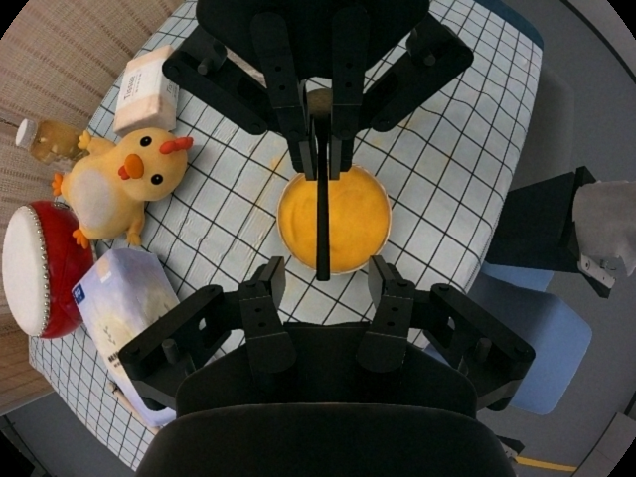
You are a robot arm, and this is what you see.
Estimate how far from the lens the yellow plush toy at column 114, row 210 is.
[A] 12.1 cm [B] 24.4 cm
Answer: B
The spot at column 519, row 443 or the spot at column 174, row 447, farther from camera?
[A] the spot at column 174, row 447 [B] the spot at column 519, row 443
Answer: B
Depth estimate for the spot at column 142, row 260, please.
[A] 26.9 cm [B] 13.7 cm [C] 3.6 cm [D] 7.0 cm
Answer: A
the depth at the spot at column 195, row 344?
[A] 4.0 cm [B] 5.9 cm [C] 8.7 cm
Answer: C
